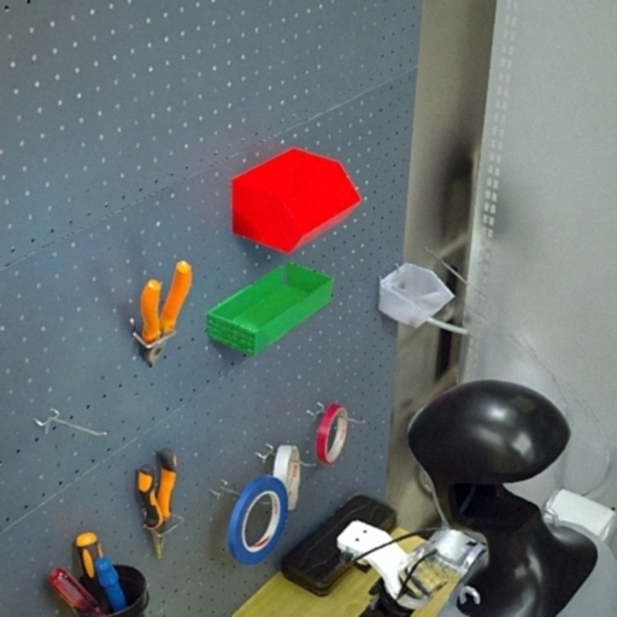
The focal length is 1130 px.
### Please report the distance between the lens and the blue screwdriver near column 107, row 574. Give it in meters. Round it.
The depth of the blue screwdriver near column 107, row 574 is 1.3 meters.

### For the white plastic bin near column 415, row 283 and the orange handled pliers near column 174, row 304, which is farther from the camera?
Comparing how far the white plastic bin near column 415, row 283 and the orange handled pliers near column 174, row 304 are from the camera, the farther is the white plastic bin.

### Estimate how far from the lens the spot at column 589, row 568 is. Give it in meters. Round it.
The image puts the spot at column 589, row 568 at a depth of 1.1 meters.

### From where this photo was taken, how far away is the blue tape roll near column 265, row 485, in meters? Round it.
In this image, the depth of the blue tape roll near column 265, row 485 is roughly 1.5 meters.

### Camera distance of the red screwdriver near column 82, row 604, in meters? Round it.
The estimated depth of the red screwdriver near column 82, row 604 from the camera is 1.2 meters.

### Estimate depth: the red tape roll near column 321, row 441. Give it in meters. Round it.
The range from the camera to the red tape roll near column 321, row 441 is 1.6 meters.

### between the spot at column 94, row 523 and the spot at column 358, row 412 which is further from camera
As for the spot at column 94, row 523 and the spot at column 358, row 412, the farther away is the spot at column 358, row 412.

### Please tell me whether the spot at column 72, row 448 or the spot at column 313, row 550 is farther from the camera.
Between the spot at column 313, row 550 and the spot at column 72, row 448, the one that lies farther from the camera is the spot at column 313, row 550.

